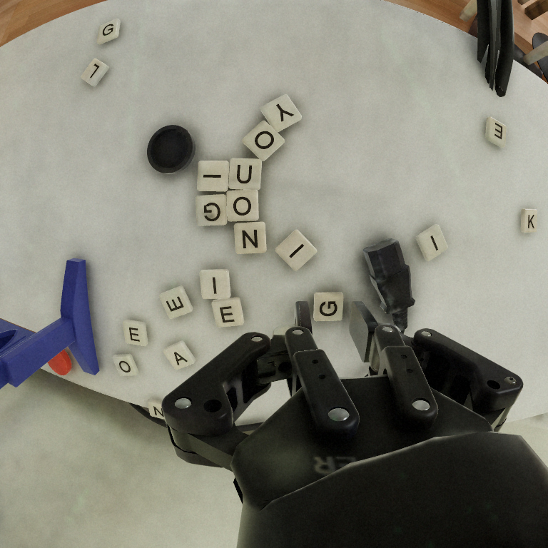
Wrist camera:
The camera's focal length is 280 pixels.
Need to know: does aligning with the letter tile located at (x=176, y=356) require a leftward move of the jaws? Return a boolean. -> True
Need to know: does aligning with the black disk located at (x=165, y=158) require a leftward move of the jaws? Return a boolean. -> True
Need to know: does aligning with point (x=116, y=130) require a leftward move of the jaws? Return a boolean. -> True
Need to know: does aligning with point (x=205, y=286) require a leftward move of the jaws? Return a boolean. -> True
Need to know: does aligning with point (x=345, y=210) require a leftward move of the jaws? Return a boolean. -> False
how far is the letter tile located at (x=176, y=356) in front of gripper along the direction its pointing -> 0.009 m.
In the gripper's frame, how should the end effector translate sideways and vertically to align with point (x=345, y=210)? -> 0.010 m right and 0.066 m up.
